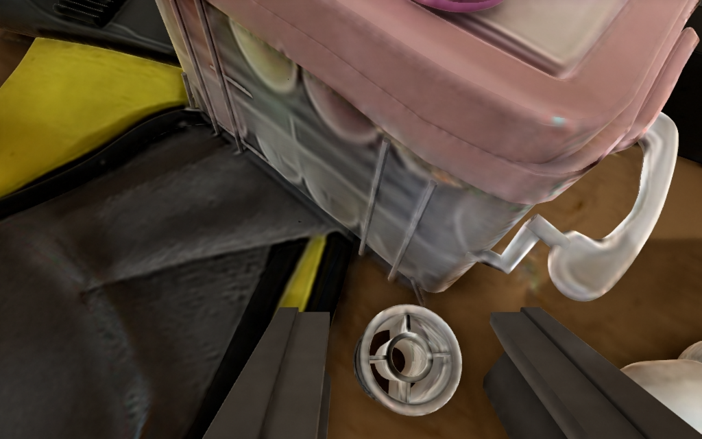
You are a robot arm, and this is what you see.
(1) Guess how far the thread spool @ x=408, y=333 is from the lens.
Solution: 8.3 centimeters
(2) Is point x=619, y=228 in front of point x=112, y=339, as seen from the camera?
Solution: yes
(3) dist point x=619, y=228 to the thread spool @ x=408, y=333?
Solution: 5.2 centimeters
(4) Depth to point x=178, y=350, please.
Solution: 10.4 centimeters
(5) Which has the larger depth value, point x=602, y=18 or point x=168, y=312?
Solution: point x=168, y=312
